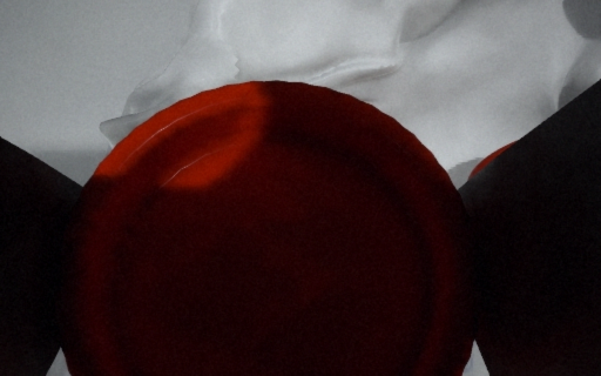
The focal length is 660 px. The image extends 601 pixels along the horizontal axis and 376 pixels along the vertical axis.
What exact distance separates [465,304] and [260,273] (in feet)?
0.085

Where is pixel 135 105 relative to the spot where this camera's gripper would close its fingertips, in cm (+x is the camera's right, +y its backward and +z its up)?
(-3.7, -7.6, 2.6)

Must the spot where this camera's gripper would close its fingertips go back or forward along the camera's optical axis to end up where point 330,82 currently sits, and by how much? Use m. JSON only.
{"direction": "forward", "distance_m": 0.087}

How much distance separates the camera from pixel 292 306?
0.271 ft

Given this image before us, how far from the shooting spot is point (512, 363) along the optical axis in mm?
68

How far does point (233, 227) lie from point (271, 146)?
1.3 cm

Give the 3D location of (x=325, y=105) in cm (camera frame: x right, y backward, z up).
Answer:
(0.3, -8.5, 1.1)

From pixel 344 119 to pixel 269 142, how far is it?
12mm

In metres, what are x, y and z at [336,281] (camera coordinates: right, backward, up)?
(0.005, -0.084, -0.012)

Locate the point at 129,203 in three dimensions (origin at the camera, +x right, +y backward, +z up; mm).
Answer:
(-22, -86, -2)

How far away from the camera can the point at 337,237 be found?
0.086 m

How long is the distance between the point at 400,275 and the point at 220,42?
95 mm

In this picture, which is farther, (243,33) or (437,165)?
(243,33)

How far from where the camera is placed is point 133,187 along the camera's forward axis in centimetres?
8.5

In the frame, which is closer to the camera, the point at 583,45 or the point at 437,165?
the point at 437,165

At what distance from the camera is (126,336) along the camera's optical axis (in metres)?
0.081

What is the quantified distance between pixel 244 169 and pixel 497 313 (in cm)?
3.8

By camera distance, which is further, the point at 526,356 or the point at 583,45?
the point at 583,45

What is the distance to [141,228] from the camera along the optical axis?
0.284ft

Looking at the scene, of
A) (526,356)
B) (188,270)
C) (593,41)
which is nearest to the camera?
(526,356)

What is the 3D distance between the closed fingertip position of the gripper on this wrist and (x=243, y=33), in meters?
0.084

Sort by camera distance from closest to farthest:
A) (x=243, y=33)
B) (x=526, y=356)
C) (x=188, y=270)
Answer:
(x=526, y=356)
(x=188, y=270)
(x=243, y=33)

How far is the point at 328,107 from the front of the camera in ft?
0.280

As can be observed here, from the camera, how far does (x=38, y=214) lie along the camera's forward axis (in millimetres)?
72

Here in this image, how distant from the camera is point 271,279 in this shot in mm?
84

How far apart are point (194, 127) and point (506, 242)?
0.042 metres

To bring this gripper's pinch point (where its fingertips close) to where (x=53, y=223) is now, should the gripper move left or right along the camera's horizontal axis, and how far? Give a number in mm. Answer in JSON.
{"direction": "left", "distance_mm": 24}
